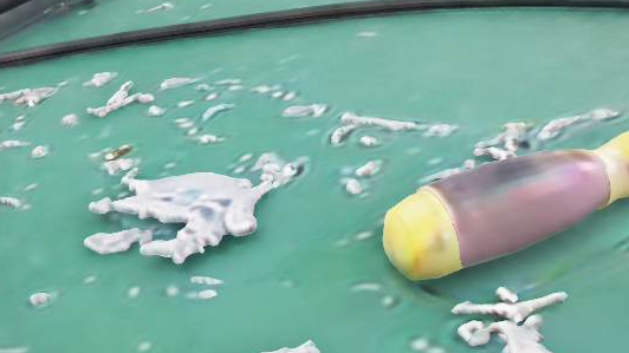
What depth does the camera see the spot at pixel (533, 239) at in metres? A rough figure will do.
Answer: 0.23 m
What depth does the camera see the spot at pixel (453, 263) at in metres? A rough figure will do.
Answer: 0.22 m
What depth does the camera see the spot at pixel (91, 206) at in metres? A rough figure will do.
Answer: 0.28 m
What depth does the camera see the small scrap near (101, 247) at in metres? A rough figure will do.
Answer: 0.26 m
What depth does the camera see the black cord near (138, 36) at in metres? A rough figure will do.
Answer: 0.38 m
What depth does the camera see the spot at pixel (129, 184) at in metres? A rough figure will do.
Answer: 0.29 m
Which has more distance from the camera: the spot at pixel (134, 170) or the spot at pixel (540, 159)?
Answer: The spot at pixel (134, 170)
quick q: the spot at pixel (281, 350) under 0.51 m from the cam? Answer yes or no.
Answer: Yes
